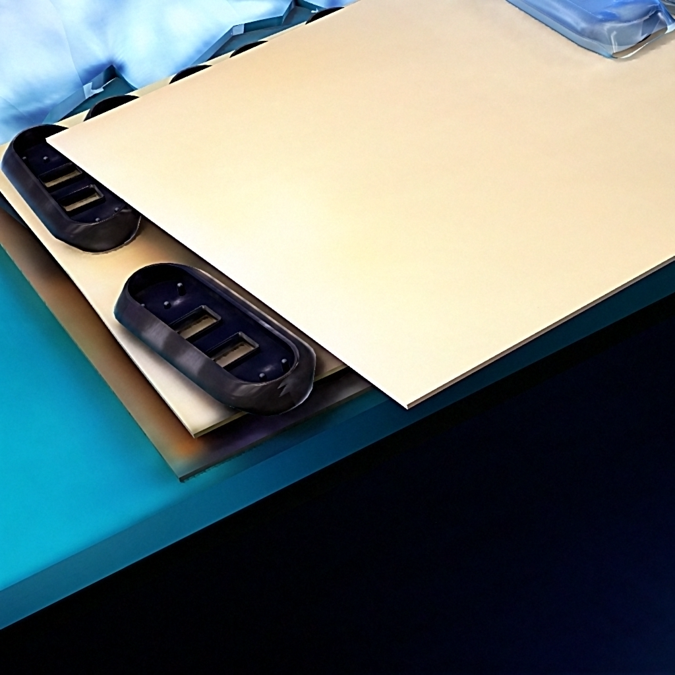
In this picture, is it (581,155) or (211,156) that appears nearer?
(581,155)

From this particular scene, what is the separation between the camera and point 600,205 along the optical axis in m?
0.923

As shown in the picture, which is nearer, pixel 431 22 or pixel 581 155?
pixel 581 155

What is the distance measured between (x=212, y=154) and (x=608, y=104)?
0.249 metres

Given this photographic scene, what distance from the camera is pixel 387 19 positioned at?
3.759 ft

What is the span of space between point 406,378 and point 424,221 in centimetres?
14.0

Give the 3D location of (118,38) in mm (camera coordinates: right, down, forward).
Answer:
(-170, -231, 1273)

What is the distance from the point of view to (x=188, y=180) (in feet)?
3.348

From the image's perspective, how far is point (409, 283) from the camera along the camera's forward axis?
896 mm

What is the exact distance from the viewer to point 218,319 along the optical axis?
92.9 centimetres

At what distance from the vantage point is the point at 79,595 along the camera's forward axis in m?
0.887

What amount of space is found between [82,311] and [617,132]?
34.2 centimetres

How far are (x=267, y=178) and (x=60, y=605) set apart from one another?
0.955 feet

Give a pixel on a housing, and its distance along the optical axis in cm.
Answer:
[256, 376], 88.4 cm

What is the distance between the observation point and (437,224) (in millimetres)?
936

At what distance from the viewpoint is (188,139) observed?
106.1 centimetres

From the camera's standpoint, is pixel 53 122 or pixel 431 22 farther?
pixel 53 122

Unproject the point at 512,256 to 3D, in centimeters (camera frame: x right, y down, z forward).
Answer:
(9.6, -4.4, 90.0)
